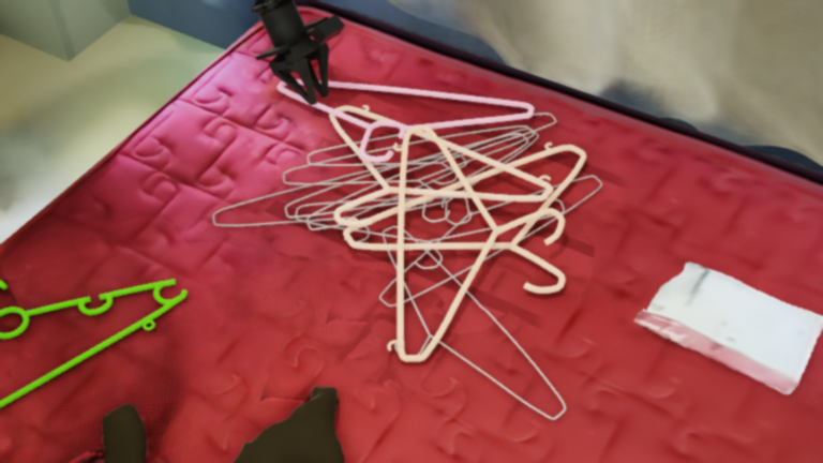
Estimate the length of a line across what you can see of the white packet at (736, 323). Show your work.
Actual span ≈ 20.4 cm
Edge pixels: (660, 288), (809, 357)
Span in pixels = √((809 − 660)² + (357 − 288)²) = 164 px
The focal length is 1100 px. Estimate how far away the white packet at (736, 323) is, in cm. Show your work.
Depth = focal length × actual span / span in pixels = 1100 × 20.4 / 164 = 136.8 cm
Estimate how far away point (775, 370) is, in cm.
136.4
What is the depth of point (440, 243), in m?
1.496
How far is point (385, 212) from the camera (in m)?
1.529
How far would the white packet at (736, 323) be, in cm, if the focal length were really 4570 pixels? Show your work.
Depth = focal length × actual span / span in pixels = 4570 × 20.4 / 164 = 568.5 cm
